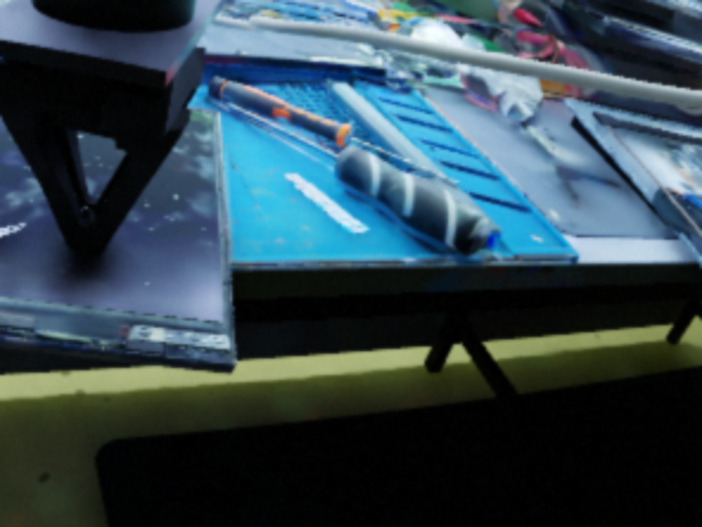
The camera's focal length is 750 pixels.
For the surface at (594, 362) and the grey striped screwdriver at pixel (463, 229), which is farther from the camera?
surface at (594, 362)
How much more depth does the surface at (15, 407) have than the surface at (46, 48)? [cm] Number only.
94.5
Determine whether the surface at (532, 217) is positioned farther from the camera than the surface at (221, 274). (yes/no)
yes
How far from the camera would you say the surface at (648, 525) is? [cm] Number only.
134.6
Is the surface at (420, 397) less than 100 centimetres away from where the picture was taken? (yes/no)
no
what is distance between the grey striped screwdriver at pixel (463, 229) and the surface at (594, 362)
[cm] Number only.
150.0
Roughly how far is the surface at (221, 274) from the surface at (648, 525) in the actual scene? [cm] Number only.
132.4
